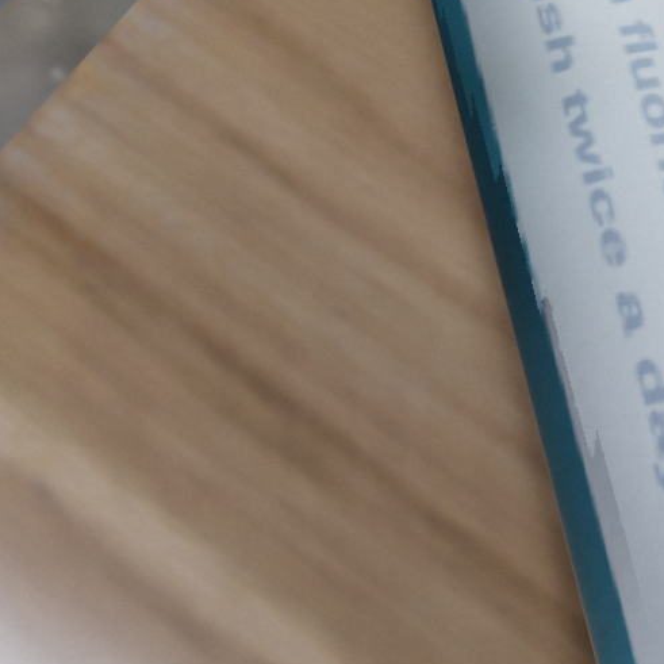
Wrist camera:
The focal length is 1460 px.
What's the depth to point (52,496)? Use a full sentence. In this image, the depth of point (52,496) is roughly 189 mm.
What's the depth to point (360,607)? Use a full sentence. In this image, the depth of point (360,607) is roughly 182 mm.
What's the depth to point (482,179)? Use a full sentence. In this image, the depth of point (482,179) is roughly 182 mm.
